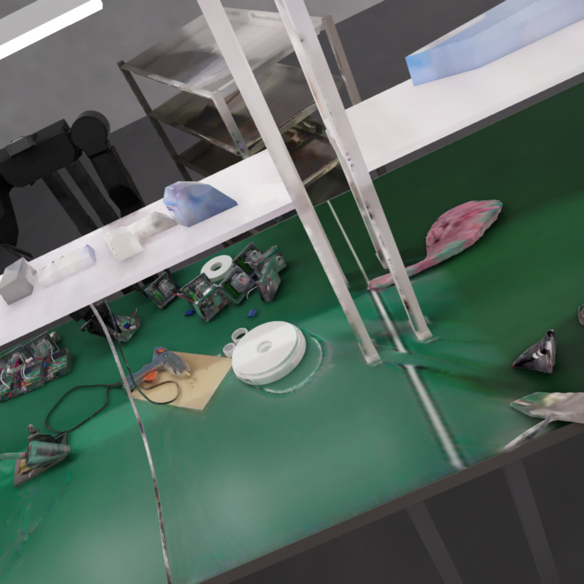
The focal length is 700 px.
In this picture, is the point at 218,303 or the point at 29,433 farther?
the point at 218,303

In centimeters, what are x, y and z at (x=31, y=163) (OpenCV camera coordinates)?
(-88.3, -43.5, 236.8)

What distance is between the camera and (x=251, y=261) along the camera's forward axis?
2.139m

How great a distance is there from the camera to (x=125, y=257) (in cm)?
154.6

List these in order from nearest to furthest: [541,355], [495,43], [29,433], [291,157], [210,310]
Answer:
[541,355] → [495,43] → [29,433] → [210,310] → [291,157]

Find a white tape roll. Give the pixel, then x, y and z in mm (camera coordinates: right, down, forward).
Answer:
(278, 333), at (-35, 111, 1851)

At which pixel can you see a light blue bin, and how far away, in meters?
(469, 43), 1.526 meters

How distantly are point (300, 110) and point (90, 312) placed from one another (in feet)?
3.035

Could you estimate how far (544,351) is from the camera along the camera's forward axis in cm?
142.1

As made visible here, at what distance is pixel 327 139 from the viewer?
8.598ft

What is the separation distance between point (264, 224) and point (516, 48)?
1.378m

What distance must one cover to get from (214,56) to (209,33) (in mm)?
291

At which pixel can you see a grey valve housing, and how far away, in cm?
(161,286), 220.8 cm

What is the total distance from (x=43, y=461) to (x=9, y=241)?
842 millimetres

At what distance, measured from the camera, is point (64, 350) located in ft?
7.208

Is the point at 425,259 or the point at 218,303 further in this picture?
the point at 218,303

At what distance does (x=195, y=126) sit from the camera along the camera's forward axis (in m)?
2.619

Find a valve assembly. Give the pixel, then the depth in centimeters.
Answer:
(239,288), 207.7 centimeters

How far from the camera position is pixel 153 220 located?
61.60 inches

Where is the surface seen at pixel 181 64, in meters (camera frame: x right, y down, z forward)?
(-0.403, -0.825, 2.541)

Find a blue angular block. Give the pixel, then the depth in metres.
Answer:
[199,195], 1.502 metres

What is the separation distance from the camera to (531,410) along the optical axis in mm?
1396
